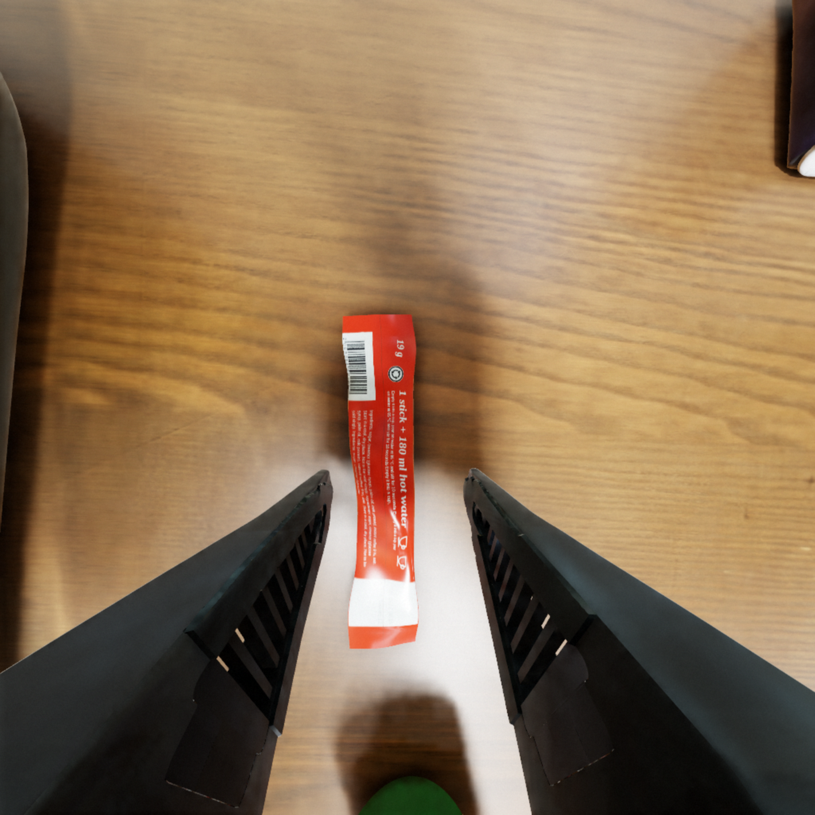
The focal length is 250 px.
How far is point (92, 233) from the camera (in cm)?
11.2
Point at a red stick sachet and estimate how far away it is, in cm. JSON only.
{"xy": [388, 597], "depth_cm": 11.3}
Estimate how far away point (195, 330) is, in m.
0.115
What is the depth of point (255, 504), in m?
0.118
